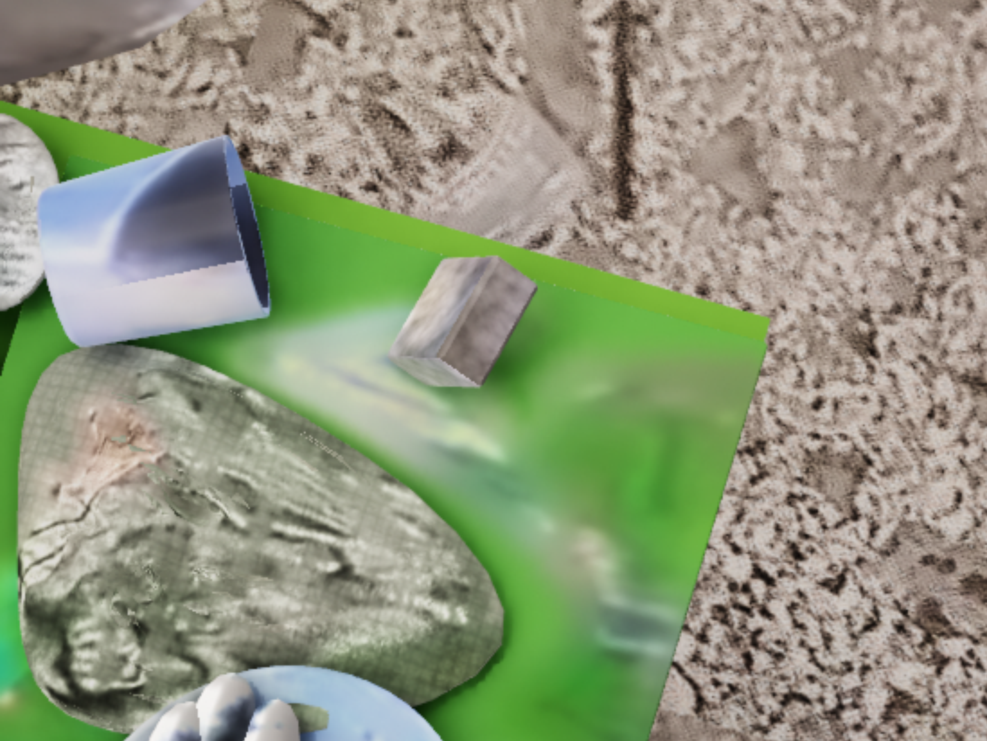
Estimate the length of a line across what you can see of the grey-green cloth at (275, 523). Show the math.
Real size ≈ 21.0 cm
Endpoints: (18, 548), (433, 509)
Size in pixels = sqrt((433 - 18)^2 + (548 - 509)^2) = 417 px
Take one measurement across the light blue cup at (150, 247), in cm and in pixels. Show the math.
Real size ≈ 8.8 cm
Endpoints: (131, 162), (170, 332)
Size in pixels = sqrt((170 - 131)^2 + (332 - 162)^2) = 174 px
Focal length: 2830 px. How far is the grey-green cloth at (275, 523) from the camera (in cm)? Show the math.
Depth = focal length * real size / size in pixels = 2830 * 21.0 / 417 = 142.5 cm
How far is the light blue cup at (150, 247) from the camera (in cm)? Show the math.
Depth = focal length * real size / size in pixels = 2830 * 8.8 / 174 = 143.1 cm
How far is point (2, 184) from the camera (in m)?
1.476
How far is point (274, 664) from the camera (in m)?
1.404
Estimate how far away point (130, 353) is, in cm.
147.2
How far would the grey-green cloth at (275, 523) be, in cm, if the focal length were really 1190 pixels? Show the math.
Depth = focal length * real size / size in pixels = 1190 * 21.0 / 417 = 59.9 cm
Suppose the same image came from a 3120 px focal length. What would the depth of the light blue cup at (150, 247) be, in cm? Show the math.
Depth = focal length * real size / size in pixels = 3120 * 8.8 / 174 = 157.8 cm
